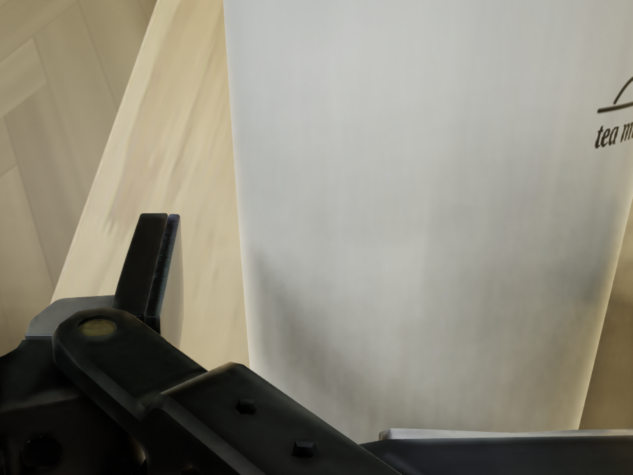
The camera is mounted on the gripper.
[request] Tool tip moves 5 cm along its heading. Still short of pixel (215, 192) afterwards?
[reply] Yep
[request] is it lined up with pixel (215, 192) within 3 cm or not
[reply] Nope
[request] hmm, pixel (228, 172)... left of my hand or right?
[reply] left
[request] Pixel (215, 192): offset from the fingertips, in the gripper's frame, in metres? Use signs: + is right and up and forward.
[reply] (-0.041, -0.031, 0.097)
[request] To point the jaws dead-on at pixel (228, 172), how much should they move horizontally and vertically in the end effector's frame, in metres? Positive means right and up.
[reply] (-0.037, -0.025)
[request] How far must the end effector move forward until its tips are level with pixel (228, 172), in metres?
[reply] 0.099
